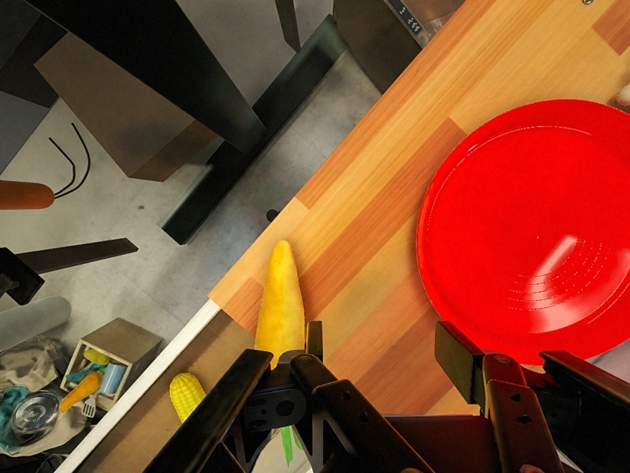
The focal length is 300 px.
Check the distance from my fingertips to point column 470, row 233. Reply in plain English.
Straight-line range from the fingertips to point column 470, row 233: 4.5 in.
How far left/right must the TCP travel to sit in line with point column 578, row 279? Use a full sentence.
In the left-right direction, point column 578, row 279 is displaced from the claw by 6.4 in to the right.
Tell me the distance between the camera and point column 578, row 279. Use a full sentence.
Measured from the camera, point column 578, row 279 is 8.7 in away.
